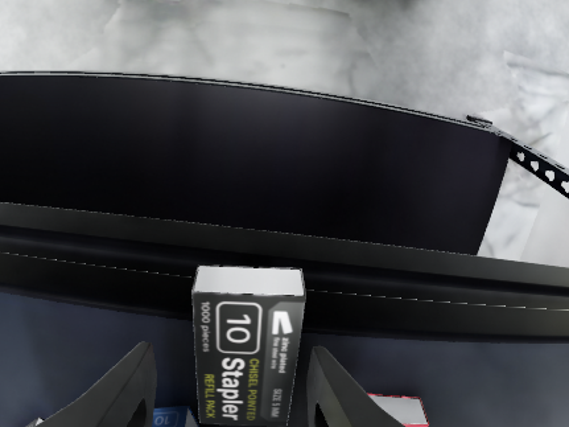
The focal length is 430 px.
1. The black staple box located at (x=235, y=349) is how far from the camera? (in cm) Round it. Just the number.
11
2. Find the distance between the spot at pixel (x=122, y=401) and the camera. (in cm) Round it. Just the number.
7
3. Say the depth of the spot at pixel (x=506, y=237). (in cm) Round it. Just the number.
77
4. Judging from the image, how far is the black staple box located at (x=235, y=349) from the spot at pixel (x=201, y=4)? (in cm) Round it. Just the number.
59
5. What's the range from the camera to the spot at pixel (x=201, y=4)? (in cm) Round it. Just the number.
58
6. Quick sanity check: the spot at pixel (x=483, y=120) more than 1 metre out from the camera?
no
